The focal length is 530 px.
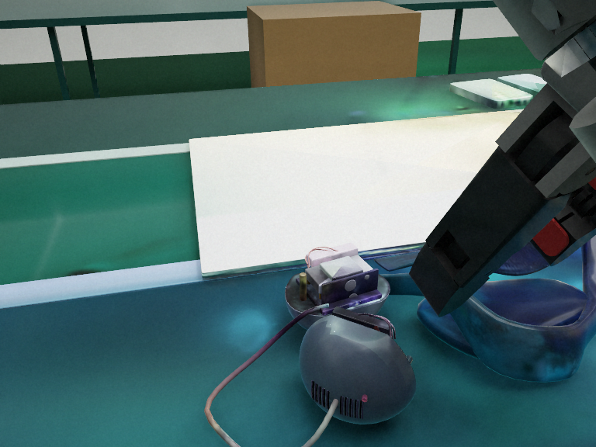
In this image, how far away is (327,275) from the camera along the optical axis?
18.83 inches

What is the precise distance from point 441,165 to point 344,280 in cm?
45.2

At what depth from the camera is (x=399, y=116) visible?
1.140m

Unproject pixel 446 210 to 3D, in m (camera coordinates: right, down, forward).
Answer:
(0.201, -0.017, 0.712)

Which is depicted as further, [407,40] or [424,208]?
[407,40]

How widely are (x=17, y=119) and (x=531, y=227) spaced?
3.840 feet

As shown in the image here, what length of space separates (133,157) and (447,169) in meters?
0.544

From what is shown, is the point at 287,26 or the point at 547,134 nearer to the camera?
the point at 547,134

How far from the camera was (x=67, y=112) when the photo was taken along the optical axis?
120.7 centimetres

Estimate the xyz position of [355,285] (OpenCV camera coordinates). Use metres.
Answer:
(0.052, 0.056, 0.476)

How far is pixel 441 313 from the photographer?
1.235 feet

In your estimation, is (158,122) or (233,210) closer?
(233,210)

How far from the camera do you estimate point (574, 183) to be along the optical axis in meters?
0.270

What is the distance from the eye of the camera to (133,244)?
0.671 m

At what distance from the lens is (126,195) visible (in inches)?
31.56

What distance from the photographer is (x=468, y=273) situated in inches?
12.94

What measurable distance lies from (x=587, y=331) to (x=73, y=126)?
1.023 m
